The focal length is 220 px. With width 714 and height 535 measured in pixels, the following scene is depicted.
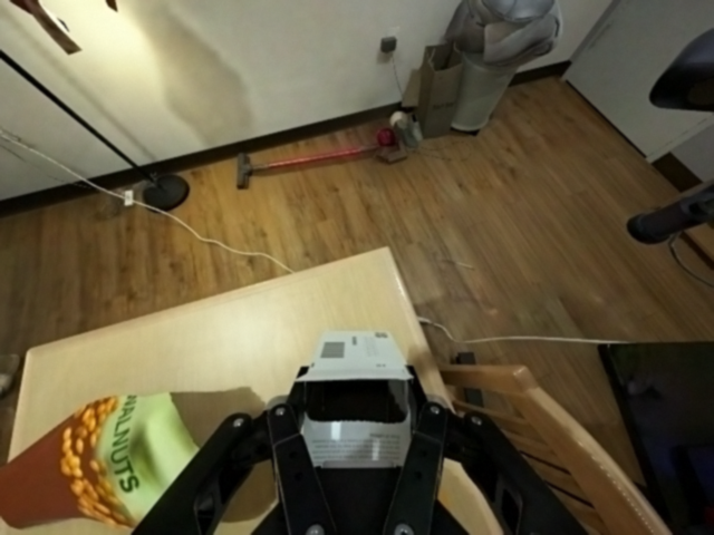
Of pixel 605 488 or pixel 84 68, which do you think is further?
pixel 84 68

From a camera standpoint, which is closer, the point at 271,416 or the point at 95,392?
the point at 271,416

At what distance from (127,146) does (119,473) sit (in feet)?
5.701

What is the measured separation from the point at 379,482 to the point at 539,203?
1.885 m

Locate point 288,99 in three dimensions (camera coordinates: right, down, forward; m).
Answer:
(-0.423, -1.036, 1.349)

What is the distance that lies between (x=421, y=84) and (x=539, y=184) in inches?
41.21

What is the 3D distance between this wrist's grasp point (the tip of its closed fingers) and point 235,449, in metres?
0.085

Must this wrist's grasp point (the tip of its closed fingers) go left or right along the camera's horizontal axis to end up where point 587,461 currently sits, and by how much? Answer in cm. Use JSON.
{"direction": "right", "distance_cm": 31.2}

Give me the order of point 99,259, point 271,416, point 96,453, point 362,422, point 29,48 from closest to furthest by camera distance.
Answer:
point 271,416
point 362,422
point 96,453
point 29,48
point 99,259

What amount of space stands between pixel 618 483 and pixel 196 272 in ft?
5.316

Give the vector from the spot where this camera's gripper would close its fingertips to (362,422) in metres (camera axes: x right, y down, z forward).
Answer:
(0.003, 0.019, -0.027)

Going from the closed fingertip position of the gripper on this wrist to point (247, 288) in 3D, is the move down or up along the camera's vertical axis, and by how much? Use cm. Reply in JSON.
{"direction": "up", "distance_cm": 3.5}

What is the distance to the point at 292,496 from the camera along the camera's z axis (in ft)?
0.237

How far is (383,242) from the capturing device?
1.342 metres

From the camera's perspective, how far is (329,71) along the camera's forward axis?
1.292m

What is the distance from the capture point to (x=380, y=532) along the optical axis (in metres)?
0.069

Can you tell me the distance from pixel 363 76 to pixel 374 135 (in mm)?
350

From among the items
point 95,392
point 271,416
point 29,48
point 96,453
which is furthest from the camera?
point 29,48

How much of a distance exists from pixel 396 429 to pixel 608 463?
0.372 meters

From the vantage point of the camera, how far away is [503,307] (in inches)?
47.82

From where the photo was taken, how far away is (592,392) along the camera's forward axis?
1076mm

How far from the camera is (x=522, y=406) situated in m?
0.340

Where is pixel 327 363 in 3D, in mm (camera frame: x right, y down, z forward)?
(-21, 68, 153)

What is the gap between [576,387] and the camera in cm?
108.4

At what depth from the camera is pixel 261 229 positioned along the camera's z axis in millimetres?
1366

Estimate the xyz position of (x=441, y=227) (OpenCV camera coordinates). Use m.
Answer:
(0.531, -0.250, 1.379)

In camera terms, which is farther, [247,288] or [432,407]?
[247,288]
